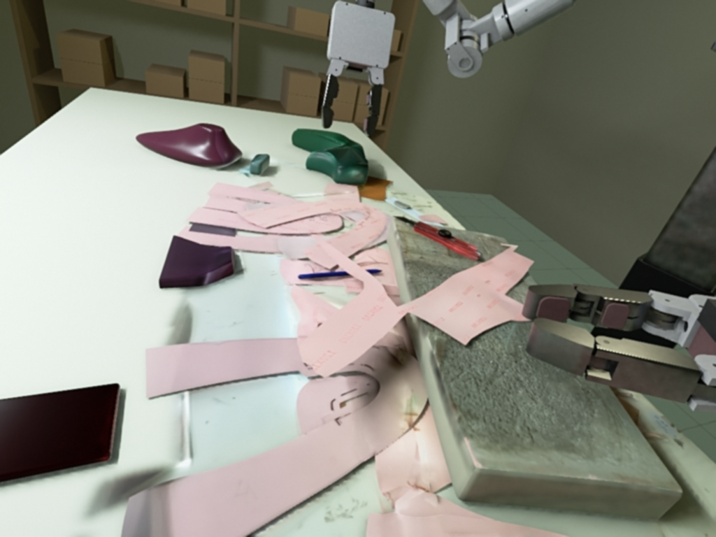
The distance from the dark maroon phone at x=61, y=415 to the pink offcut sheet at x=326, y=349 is 0.231 metres.
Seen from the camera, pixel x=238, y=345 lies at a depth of 0.455 metres.
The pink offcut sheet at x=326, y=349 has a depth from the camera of 0.405 metres.
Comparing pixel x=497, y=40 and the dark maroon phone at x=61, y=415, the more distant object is pixel x=497, y=40.
